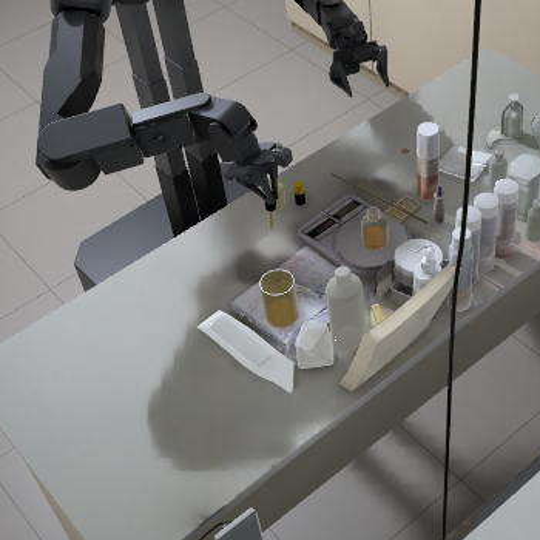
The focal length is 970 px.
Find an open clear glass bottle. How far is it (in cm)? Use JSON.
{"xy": [374, 230], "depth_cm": 195.2}
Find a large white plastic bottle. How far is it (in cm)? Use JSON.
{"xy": [344, 324], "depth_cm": 180.3}
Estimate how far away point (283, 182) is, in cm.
220.7
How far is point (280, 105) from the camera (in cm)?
359.7
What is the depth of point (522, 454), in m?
2.537
